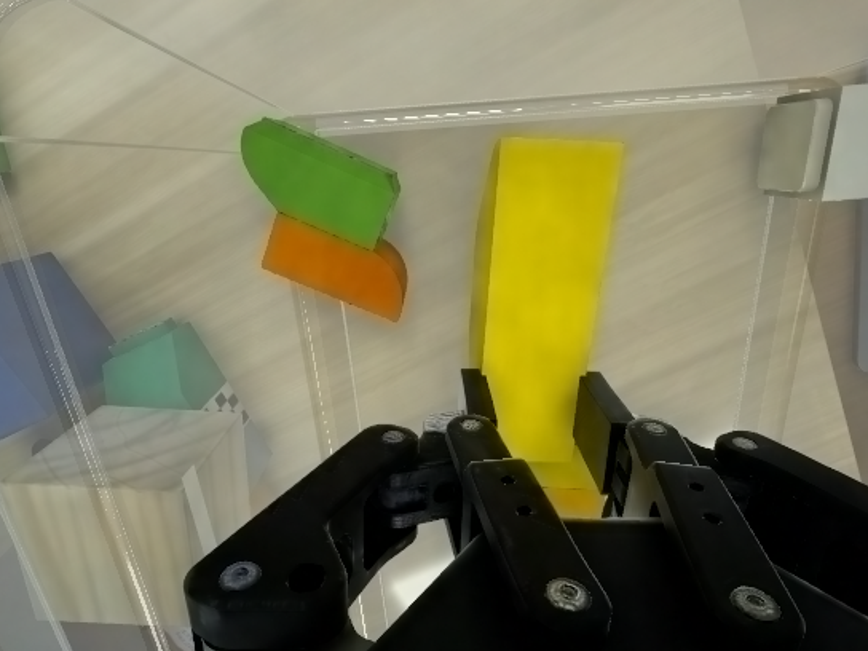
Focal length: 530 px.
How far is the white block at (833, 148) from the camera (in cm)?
14.9
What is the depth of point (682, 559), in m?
0.083
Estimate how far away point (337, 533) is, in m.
0.096
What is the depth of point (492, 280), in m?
0.148
